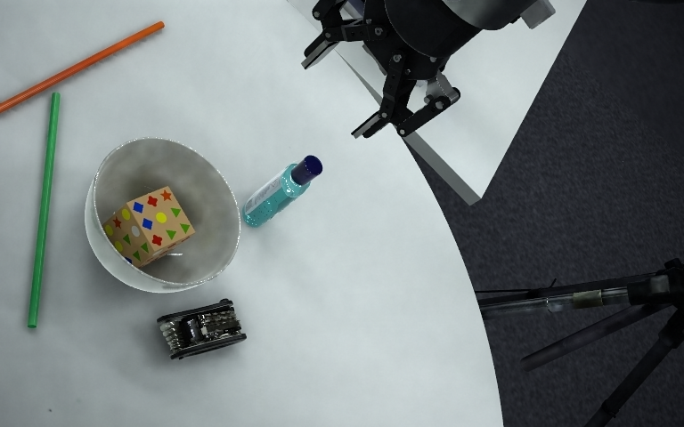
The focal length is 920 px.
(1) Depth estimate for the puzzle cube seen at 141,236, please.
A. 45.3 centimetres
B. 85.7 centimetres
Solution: B
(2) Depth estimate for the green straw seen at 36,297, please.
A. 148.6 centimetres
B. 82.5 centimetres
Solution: B
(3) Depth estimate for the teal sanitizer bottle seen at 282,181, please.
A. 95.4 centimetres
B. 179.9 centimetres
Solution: A
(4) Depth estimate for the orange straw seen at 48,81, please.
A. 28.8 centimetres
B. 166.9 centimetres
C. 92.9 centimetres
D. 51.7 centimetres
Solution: C
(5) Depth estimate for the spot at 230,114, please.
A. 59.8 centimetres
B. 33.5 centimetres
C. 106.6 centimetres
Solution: C
